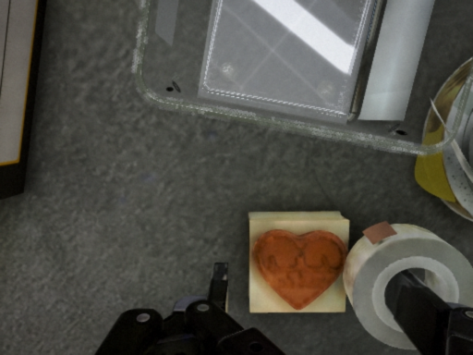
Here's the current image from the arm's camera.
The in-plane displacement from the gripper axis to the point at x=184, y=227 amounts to 6.3 centimetres to the left and 1.5 centimetres up.
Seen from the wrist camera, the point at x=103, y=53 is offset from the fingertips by 10.3 centimetres to the left.
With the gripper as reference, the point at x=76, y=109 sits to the left.
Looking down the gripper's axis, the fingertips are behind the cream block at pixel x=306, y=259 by 0.5 centimetres.
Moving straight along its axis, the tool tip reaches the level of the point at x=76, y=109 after 2.5 centimetres.
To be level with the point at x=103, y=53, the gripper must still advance 2.5 centimetres.
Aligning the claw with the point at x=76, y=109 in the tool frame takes 11.9 centimetres to the left and 8.1 centimetres up.
